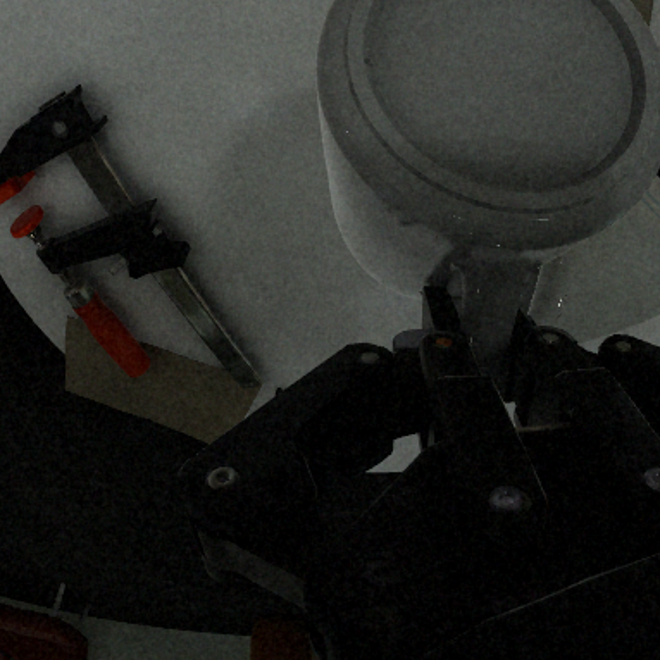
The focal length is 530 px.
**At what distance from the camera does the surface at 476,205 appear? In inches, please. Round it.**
~4 inches

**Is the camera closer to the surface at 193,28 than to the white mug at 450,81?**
nope

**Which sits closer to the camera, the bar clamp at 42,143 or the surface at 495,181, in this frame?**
the surface at 495,181

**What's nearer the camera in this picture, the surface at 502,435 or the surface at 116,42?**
the surface at 502,435

